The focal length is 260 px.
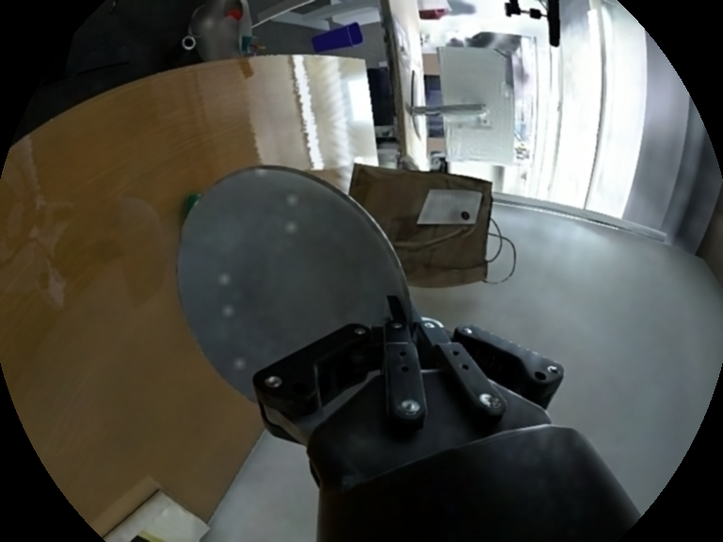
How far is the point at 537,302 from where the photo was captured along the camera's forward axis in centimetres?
55.0

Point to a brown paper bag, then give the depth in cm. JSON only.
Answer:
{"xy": [445, 255], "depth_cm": 54.2}

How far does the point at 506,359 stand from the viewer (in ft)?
0.322

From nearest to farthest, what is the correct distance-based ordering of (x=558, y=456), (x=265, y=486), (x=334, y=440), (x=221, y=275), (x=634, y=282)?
1. (x=558, y=456)
2. (x=334, y=440)
3. (x=221, y=275)
4. (x=265, y=486)
5. (x=634, y=282)

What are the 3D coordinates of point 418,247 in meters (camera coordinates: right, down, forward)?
(0.125, -0.053, 0.553)

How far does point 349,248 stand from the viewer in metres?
0.190

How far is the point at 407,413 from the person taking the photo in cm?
6.4

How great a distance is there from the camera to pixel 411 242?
55.6 cm

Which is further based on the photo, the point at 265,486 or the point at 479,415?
the point at 265,486

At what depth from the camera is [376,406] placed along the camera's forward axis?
0.242 feet

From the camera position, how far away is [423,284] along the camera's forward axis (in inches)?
20.60

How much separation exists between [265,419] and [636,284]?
1036 mm

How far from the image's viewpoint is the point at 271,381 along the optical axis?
0.253ft

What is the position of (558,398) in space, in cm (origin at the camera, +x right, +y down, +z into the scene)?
(39.2, 25.4, 36.0)

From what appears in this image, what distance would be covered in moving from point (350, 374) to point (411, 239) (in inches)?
18.45

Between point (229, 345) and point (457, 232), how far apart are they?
0.501 metres

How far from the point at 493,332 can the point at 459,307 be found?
0.349ft

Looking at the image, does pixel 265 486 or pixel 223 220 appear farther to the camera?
pixel 265 486
